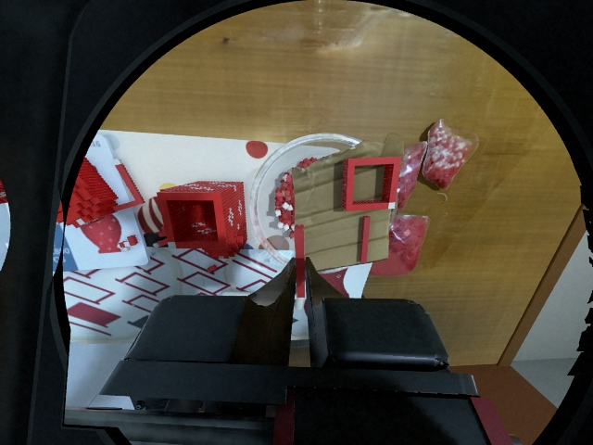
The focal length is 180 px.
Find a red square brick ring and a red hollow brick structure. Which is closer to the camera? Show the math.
Red square brick ring: at (388, 182), depth ≈ 20.1 cm
Red hollow brick structure: at (190, 217), depth ≈ 22.1 cm
Comparison: 20.1 < 22.1
Closer: red square brick ring
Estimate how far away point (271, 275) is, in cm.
30.8
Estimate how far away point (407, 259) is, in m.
0.640
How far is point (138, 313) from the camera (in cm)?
31.6
